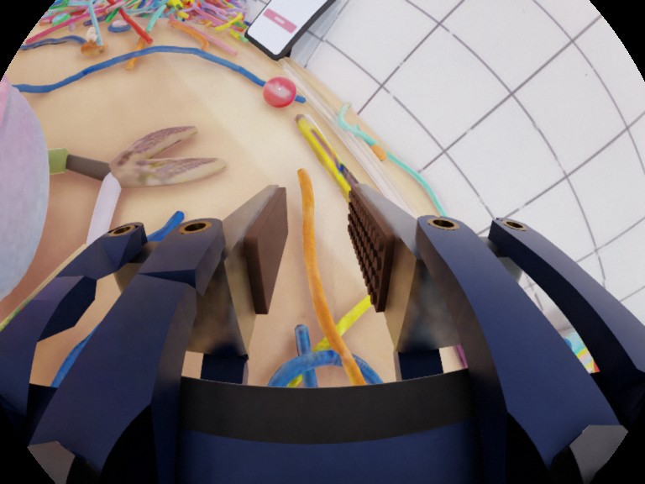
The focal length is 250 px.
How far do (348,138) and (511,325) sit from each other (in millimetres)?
220

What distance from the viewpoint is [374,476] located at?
0.01 m

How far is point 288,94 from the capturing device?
0.17 m

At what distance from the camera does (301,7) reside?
0.647ft

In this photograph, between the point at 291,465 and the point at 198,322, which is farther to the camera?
the point at 198,322

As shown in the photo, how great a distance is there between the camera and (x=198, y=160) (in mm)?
119

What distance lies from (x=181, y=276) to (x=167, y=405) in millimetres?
16

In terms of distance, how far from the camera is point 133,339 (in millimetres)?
15

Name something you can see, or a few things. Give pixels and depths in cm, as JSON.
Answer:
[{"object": "red round bead", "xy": [276, 87], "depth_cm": 16.8}, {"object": "mint green pipe cleaner", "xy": [348, 104], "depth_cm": 24.0}, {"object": "long orange cord", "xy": [353, 377], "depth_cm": 10.4}]

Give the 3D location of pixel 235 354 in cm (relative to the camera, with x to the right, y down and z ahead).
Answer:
(-1.8, 2.3, 4.5)

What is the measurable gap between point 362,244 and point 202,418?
64 millimetres

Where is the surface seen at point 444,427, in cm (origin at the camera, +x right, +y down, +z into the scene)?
(0.9, 1.4, 1.3)

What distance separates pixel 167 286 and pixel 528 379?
3.3 centimetres

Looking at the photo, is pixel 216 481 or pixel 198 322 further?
pixel 198 322

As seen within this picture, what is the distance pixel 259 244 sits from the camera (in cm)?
5.0

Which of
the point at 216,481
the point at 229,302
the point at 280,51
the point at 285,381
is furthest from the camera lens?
the point at 280,51

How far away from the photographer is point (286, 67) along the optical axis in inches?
9.20

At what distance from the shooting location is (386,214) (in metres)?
0.06
